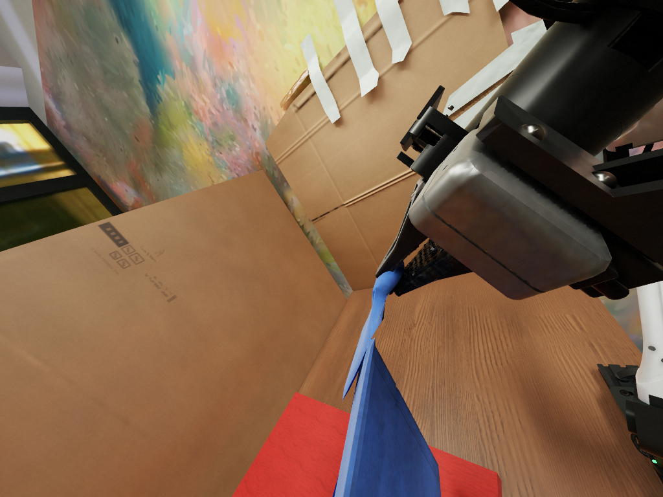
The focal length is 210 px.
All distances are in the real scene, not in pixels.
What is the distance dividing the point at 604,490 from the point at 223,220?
96.4cm

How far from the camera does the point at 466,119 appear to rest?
0.591 m

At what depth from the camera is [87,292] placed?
1.465ft

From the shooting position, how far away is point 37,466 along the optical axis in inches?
13.80

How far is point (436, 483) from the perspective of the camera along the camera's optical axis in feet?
0.864

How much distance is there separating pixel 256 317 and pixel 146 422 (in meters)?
0.324

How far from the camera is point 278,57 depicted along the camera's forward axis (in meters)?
0.746

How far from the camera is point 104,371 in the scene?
431mm

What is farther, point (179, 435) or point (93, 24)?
point (93, 24)

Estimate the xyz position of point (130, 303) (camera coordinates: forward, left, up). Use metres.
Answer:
(0.490, 0.469, -0.129)

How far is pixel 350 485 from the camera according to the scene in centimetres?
7.9

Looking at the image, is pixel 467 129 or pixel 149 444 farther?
pixel 149 444

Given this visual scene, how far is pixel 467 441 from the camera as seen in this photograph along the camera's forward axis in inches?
15.96

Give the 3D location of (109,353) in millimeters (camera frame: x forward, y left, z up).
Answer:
(443, 470, -221)

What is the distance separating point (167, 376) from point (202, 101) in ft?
3.678

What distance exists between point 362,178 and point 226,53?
0.722 metres

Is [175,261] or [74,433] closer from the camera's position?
[74,433]
